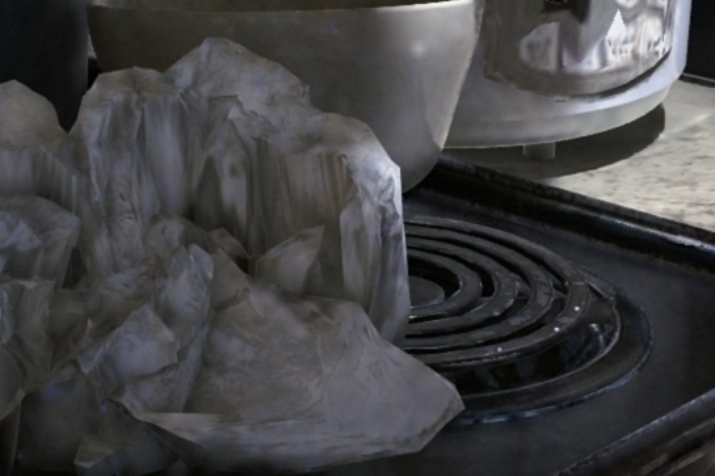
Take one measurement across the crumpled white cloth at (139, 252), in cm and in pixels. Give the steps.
True span ≈ 12.9 cm
Edge pixels: (101, 73), (185, 464)
Span in the image = √((185 − 101)² + (464 − 73)²) = 400 px
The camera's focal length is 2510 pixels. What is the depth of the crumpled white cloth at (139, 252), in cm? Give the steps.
Depth = focal length × true span / span in the image = 2510 × 12.9 / 400 = 80.9 cm
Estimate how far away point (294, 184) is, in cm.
80.7
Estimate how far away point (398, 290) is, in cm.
79.0
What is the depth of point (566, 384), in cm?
84.4
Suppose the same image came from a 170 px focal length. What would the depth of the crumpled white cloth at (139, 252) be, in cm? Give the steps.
Depth = focal length × true span / span in the image = 170 × 12.9 / 400 = 5.5 cm
